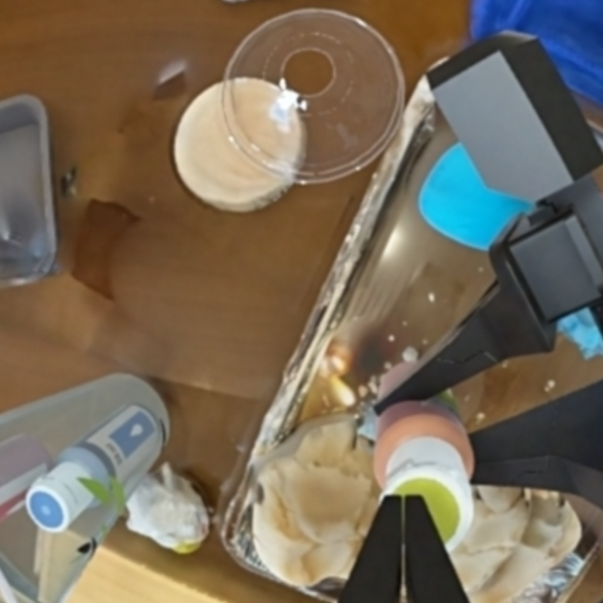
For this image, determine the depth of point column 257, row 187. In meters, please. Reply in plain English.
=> Seen from the camera, point column 257, row 187 lies at a depth of 0.29m.
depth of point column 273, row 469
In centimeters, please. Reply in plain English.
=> The distance from the camera to point column 273, row 469 is 28cm.
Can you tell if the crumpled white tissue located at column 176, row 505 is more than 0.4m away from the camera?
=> No.
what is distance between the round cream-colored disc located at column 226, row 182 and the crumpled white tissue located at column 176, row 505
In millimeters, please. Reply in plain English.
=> The 3D distance between the round cream-colored disc located at column 226, row 182 and the crumpled white tissue located at column 176, row 505 comes to 174mm.
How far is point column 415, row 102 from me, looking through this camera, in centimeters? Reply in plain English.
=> Looking through the camera, point column 415, row 102 is about 26cm away.
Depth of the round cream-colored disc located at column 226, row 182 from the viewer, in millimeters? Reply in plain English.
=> Relative to the camera, the round cream-colored disc located at column 226, row 182 sits at a depth of 287mm.
